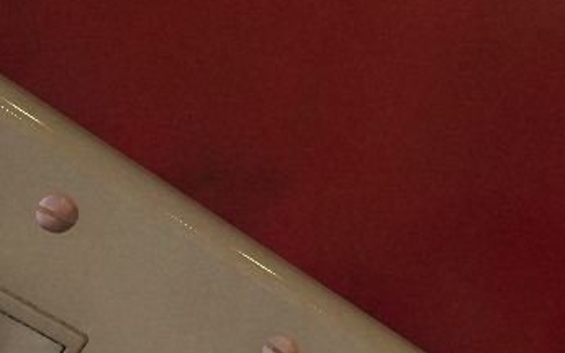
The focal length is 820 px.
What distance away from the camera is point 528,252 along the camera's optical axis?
0.167 meters

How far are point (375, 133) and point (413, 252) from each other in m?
0.025

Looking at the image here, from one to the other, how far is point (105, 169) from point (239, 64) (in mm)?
30

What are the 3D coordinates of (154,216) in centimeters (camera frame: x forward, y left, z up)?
(13.8, 2.2, -0.7)

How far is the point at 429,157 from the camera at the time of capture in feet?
0.518

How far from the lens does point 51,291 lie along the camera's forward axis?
0.136 m

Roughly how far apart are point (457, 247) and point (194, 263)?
54 millimetres

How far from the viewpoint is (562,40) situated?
0.160 metres

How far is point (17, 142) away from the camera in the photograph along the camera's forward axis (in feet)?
0.427

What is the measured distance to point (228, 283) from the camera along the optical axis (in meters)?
0.144

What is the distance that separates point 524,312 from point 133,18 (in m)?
0.098

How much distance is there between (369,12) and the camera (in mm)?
149

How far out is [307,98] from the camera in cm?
15.0

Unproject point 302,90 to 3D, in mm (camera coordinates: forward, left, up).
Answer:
(149, -4, 16)

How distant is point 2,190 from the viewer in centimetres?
13.1

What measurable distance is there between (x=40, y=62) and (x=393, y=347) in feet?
0.270

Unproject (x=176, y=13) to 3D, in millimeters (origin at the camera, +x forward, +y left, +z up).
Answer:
(141, 18, 28)

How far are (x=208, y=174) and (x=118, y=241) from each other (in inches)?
0.82
